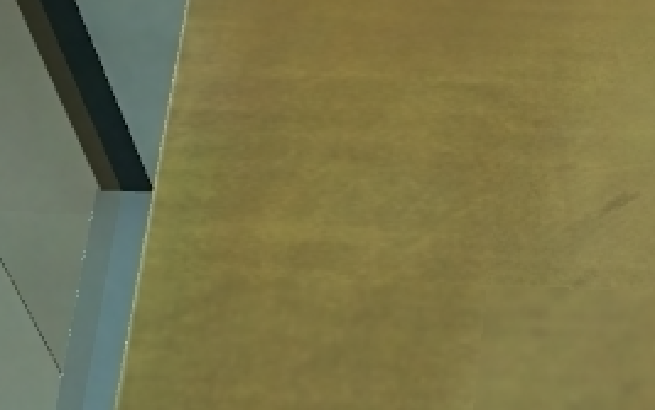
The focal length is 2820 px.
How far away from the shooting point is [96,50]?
75.42 inches

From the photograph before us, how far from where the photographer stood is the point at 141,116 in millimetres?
1989

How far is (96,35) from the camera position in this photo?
1899 millimetres

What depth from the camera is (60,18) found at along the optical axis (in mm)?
1883

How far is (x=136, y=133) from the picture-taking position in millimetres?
2012

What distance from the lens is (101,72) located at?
1.939 meters

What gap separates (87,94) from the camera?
6.459ft
